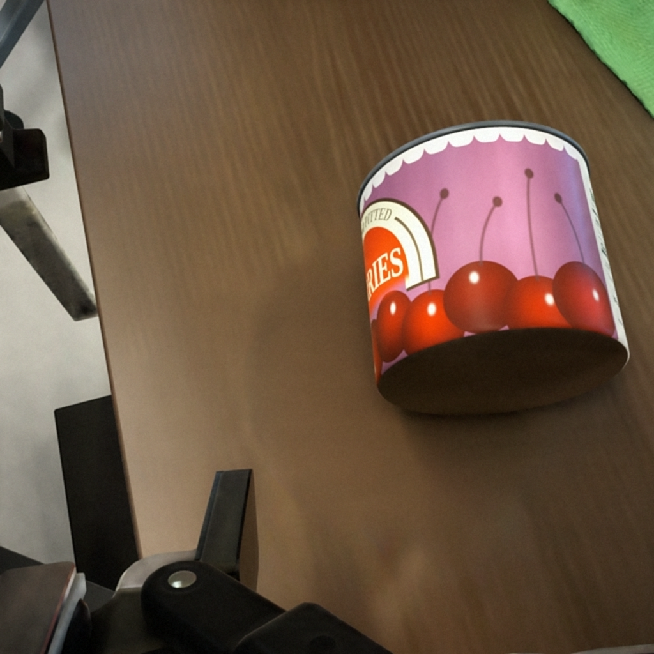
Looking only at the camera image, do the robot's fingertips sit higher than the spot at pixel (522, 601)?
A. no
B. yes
B. yes
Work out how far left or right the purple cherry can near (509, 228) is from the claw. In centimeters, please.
right 1.6 cm
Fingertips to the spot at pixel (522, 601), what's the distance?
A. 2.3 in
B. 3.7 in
A. 2.3 in
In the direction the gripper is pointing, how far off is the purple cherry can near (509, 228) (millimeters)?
20 mm
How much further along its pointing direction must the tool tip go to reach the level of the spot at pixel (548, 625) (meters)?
0.018 m
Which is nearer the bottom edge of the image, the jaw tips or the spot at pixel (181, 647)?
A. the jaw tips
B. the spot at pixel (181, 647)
B. the spot at pixel (181, 647)
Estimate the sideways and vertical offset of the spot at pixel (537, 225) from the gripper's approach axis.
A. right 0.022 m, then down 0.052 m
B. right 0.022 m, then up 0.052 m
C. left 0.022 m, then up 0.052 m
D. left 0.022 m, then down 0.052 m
B. right 0.022 m, then up 0.052 m
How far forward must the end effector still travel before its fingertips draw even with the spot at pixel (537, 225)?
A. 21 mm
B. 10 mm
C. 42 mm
A. 21 mm
